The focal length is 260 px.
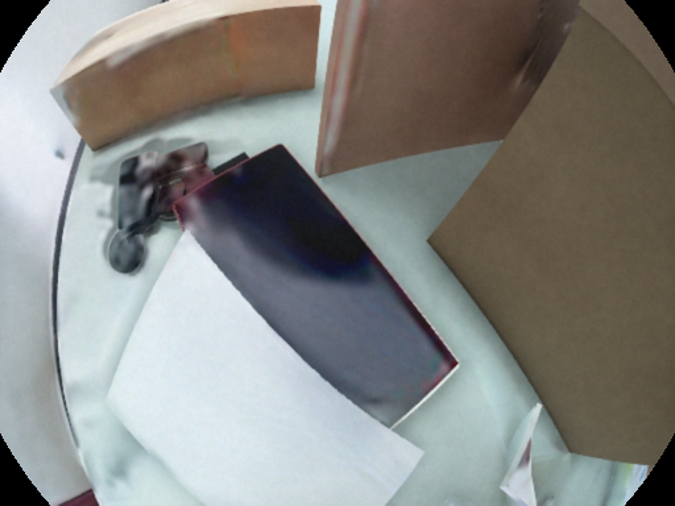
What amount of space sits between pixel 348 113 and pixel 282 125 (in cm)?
7.3

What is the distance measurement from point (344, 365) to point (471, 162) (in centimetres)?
16.8

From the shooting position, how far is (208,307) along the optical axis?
10.6cm

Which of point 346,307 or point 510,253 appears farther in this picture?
point 346,307

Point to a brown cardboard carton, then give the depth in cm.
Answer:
(141,49), 9.6 cm

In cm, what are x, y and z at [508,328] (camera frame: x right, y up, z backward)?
(9.3, -4.1, -11.9)

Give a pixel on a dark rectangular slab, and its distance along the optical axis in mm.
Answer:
(324, 266), 123 mm

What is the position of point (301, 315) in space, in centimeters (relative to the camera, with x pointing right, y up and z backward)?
(-1.6, -2.8, -11.4)

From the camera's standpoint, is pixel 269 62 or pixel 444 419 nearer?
pixel 444 419

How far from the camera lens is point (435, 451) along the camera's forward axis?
0.344ft

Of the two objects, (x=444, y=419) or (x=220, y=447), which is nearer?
(x=220, y=447)

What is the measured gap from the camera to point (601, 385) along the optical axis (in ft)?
0.221

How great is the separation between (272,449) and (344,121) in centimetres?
15.2

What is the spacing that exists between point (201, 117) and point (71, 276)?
0.148 meters

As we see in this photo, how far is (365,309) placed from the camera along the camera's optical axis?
11.8 cm

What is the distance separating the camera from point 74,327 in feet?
0.330

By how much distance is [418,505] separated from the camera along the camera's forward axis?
9.2 cm

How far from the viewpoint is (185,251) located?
113 millimetres

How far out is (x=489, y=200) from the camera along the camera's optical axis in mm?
89
